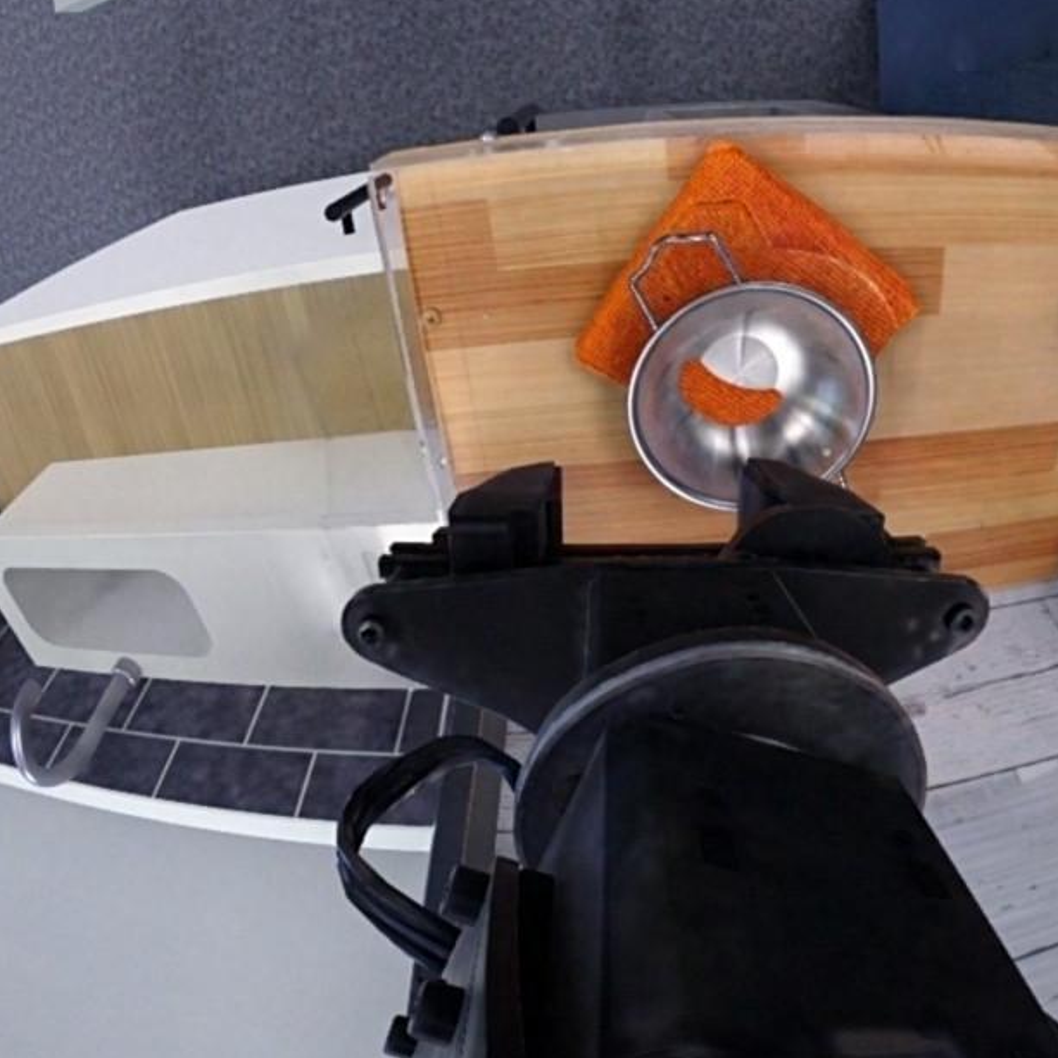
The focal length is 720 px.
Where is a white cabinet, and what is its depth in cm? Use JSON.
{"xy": [195, 239], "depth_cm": 55.4}
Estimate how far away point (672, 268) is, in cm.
26.4
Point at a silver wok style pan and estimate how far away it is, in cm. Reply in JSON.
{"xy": [820, 413], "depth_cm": 28.6}
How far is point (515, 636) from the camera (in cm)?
10.2
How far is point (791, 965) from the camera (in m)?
0.029
